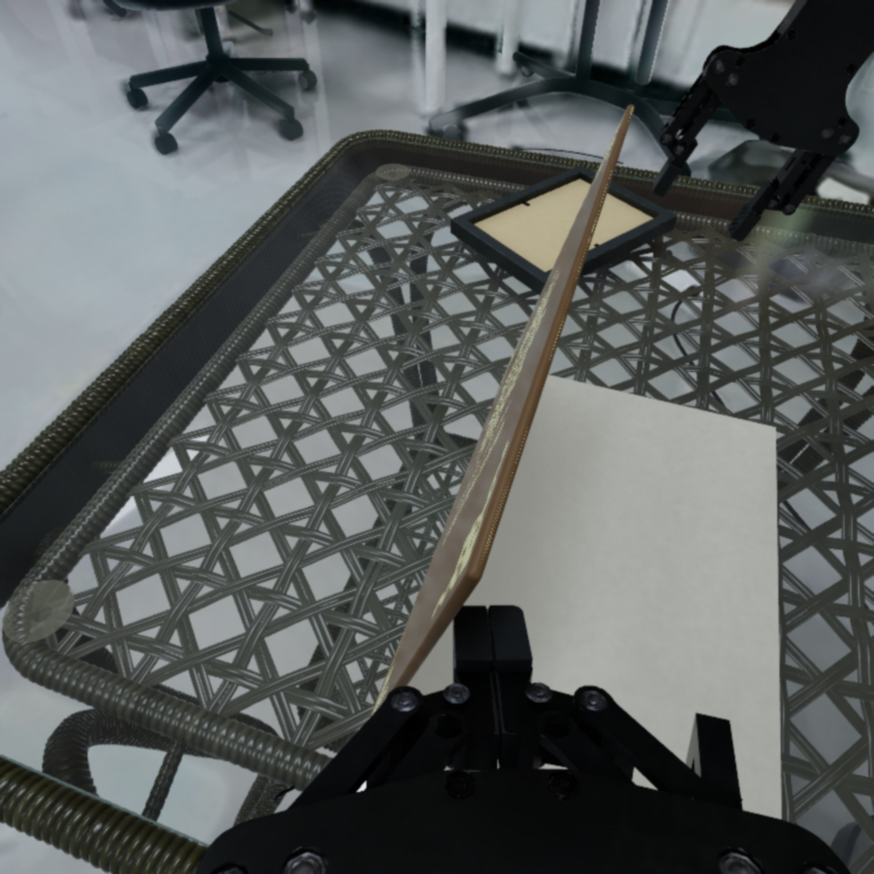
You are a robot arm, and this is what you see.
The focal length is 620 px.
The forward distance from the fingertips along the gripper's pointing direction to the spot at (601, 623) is 3.5 inches.
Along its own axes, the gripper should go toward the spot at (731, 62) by 5.7 inches right and 6.3 inches up.
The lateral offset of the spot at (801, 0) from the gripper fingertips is 6.9 inches right.
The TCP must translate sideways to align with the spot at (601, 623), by 2.2 inches right.
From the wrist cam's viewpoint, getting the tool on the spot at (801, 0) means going up.
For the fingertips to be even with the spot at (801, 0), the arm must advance 10.1 inches.
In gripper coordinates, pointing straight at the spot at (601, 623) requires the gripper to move down.
